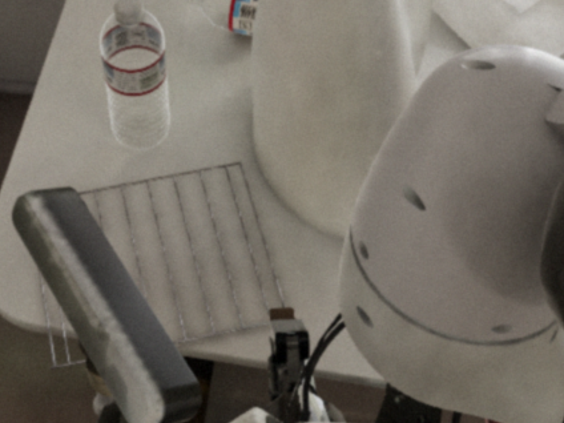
**Question:** the depth at the water bottle at (127, 63)?
**Answer:** 114.8 cm or so.

**Question:** Estimate the distance that separates the water bottle at (127, 63) and the point at (382, 232).
**Answer:** The distance is about 64.8 cm.

**Question:** Which of the point at (346, 334) and the point at (446, 174) is at the greater distance from the camera?
**Answer:** The point at (346, 334) lies farther out.

**Question:** Is the point at (496, 414) nearer the camera than the point at (216, 123), or is it the reverse?
**Answer:** The point at (496, 414) is closer to the camera.

**Question:** What distance separates the point at (387, 182) from the camera?
**Answer:** It's 54.1 cm away.

**Question:** Can you estimate how far the point at (216, 123) is from the point at (72, 173)?
**Answer:** My estimate is 16.6 cm.

**Question:** Let me check the distance from the point at (446, 174) to the point at (496, 414).
**Answer:** The distance is about 17.2 cm.

**Question:** How far is the point at (346, 334) away from the point at (387, 182)?
**Answer:** Looks like 63.1 cm.

